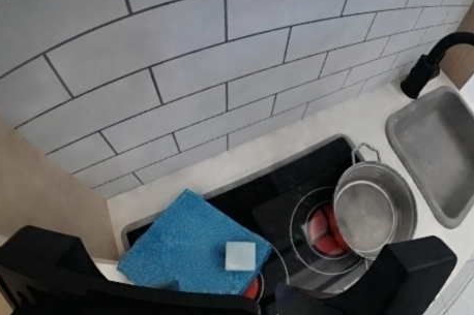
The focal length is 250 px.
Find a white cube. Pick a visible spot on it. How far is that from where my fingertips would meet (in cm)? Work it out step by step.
Where the fingertips would meet: at (227, 288), depth ≈ 14.0 cm
White cube: at (236, 256), depth ≈ 18.9 cm
Ahead = object depth − fingertip depth = 18.9 − 14.0 = 4.9 cm
Right of the fingertips ≈ 0.7 cm
Down from the fingertips ≈ 0.1 cm
Distance = √(ahead² + right² + down²) = √(4.9² + 0.7² + 0.1²) = 5.0 cm
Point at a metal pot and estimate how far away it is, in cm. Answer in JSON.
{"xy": [390, 205], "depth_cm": 23.3}
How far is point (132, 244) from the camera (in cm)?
22.2
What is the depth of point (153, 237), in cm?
21.7
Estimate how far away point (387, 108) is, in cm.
30.3
